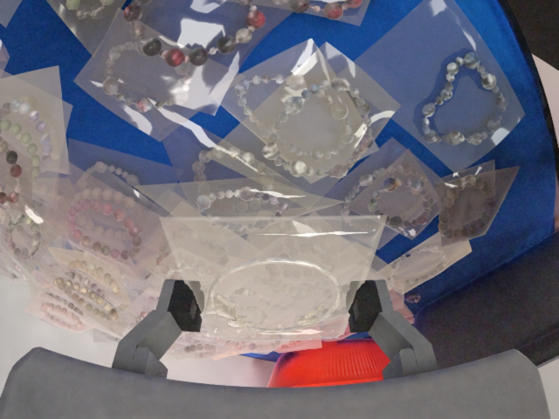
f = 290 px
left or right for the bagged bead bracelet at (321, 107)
right
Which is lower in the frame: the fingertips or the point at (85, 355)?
the point at (85, 355)
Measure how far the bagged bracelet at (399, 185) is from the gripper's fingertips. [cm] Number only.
9.6
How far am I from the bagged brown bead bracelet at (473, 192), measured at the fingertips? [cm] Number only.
15.1
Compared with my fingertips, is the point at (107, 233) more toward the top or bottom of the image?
top
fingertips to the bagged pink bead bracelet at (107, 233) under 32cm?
yes
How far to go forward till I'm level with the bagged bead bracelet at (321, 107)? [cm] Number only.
5.8
